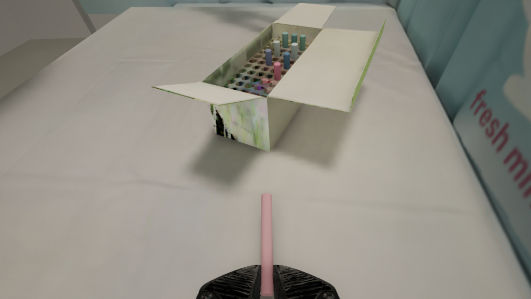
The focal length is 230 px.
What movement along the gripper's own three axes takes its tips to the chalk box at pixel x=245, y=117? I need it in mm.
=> 23 mm left, 122 mm up, 87 mm forward
